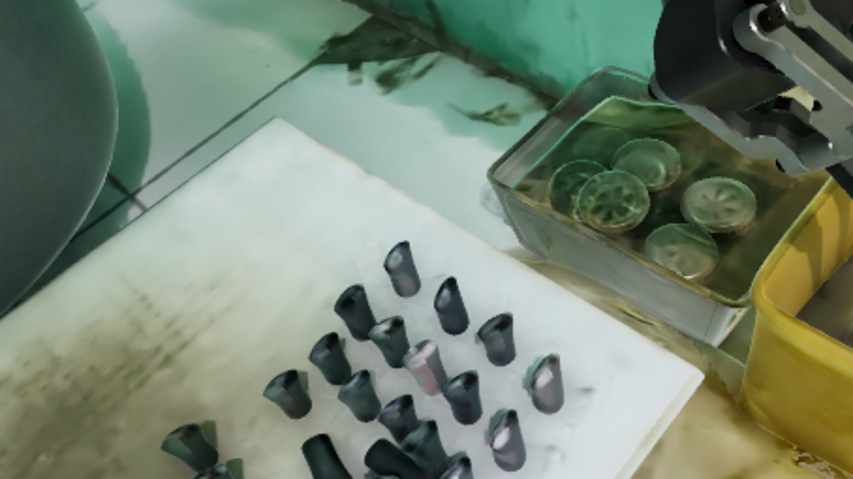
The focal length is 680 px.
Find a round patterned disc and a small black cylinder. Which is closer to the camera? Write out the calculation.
Round patterned disc: at (615, 192), depth ≈ 37.0 cm
Small black cylinder: at (401, 262), depth ≈ 25.4 cm
Comparison: 25.4 < 37.0
Answer: small black cylinder
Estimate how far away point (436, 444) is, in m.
0.217
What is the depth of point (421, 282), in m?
0.274
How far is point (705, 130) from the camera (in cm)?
38.9
